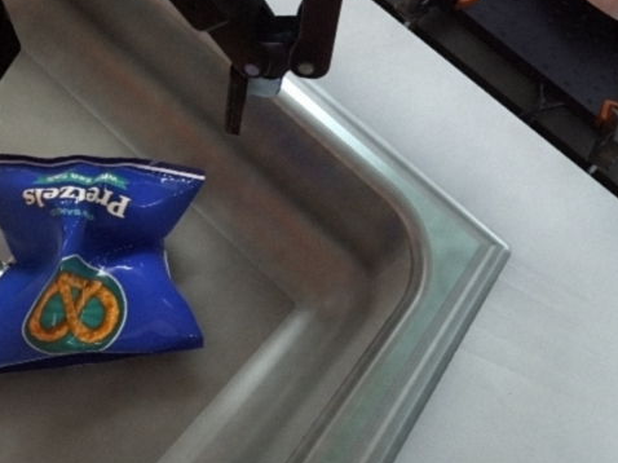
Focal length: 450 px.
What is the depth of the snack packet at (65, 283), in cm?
26.2
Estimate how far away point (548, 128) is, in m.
0.398
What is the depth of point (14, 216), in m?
0.253
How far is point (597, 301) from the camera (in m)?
0.287
